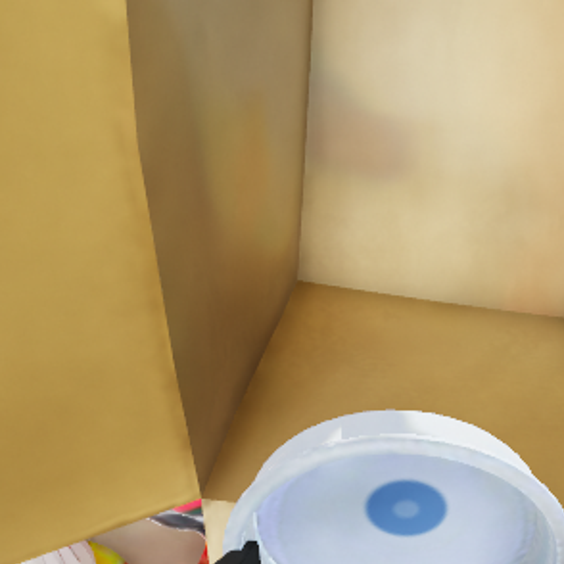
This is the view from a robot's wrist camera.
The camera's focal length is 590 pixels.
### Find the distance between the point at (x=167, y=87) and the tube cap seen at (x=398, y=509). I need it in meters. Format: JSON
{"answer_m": 0.092}

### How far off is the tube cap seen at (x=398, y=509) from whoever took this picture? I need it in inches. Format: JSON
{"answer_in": 4.2}

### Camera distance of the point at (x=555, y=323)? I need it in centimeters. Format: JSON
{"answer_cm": 25.6}

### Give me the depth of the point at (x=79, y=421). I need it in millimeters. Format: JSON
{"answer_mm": 134}

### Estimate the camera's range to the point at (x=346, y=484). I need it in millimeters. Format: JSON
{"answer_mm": 107}

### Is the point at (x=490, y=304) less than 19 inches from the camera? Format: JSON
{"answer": true}

